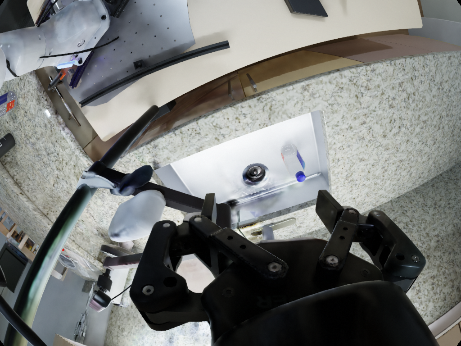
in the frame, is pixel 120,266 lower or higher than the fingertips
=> Lower.
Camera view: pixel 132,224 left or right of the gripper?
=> Left.
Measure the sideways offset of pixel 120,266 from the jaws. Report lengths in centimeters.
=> Left by 27.6 cm.
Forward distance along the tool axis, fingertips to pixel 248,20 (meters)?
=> 0.328 m.
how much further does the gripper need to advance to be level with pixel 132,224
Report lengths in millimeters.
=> 46 mm.
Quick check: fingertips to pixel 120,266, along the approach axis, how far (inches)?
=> 4.3 in.
